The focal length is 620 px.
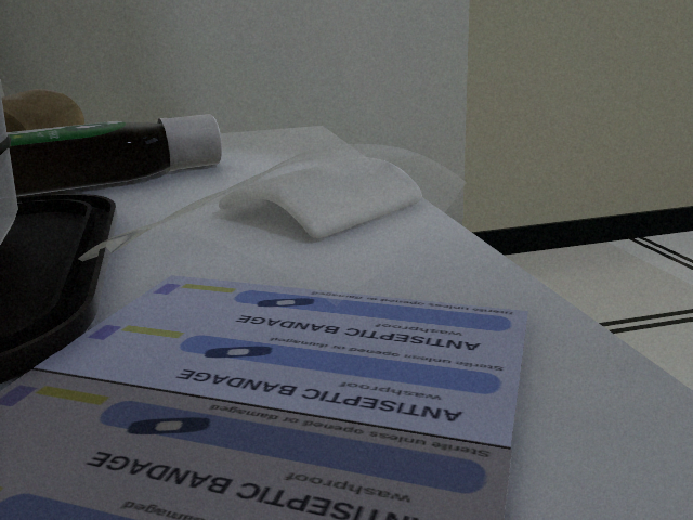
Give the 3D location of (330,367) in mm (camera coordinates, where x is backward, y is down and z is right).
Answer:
(-114, 20, -3)

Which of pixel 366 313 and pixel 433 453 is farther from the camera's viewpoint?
pixel 366 313

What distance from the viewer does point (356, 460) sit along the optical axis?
9.0 centimetres

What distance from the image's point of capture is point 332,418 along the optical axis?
3.94 inches

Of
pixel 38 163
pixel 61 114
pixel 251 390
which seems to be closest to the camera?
pixel 251 390

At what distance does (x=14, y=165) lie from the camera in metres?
0.238

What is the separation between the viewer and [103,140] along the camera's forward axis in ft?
0.824

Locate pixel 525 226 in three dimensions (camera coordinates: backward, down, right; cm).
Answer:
(-191.8, -10.2, 55.6)

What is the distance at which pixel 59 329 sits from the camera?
12.4 cm

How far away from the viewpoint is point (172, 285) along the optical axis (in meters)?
0.154

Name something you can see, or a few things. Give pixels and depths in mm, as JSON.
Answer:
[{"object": "white square sheet", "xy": [311, 210], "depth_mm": 171}, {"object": "dark brown bottle", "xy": [97, 160], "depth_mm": 251}]

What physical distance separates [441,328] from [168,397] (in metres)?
0.055

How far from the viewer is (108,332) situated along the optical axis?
13.2 cm

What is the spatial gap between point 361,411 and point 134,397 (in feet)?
0.131

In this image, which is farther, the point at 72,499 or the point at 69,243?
the point at 69,243

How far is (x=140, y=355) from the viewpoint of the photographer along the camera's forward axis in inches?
4.78

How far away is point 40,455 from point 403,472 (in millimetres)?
55

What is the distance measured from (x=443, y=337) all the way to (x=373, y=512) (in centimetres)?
4.9
